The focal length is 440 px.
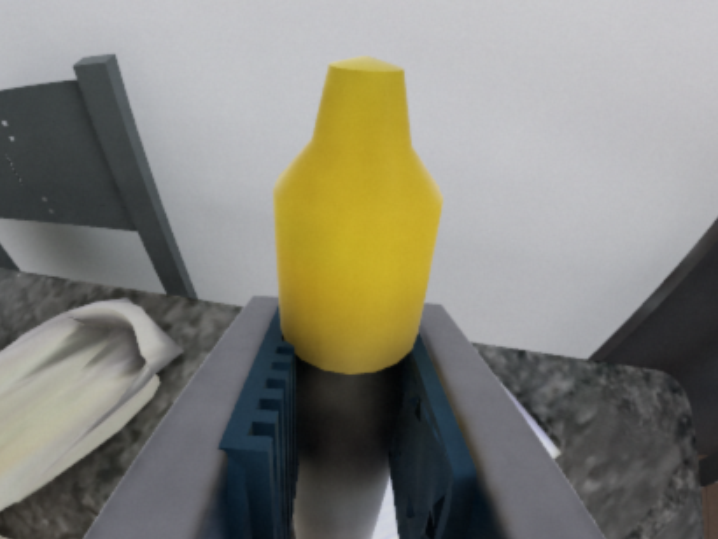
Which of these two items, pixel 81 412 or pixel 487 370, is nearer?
pixel 487 370

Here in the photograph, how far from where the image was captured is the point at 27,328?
0.29 metres

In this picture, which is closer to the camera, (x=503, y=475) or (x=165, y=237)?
(x=503, y=475)

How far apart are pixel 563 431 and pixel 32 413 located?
0.36 meters

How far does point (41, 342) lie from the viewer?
0.26 meters

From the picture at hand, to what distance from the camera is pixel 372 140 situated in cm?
3.8

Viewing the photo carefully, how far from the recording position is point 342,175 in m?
0.04

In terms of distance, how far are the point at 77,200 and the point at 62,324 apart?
8.98 inches

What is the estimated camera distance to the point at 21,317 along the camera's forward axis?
0.30 m

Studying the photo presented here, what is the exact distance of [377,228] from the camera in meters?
0.04

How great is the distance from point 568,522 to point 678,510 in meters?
0.35

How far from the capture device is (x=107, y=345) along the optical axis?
0.28 meters

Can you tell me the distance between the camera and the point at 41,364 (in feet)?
0.80

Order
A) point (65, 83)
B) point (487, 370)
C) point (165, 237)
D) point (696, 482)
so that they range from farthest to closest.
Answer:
point (165, 237) > point (65, 83) > point (696, 482) > point (487, 370)

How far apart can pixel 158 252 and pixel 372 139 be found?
0.50 meters

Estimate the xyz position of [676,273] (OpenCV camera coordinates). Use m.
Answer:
(0.398, -0.006, 0.453)

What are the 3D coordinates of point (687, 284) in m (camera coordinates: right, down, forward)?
(0.447, 0.007, 0.484)
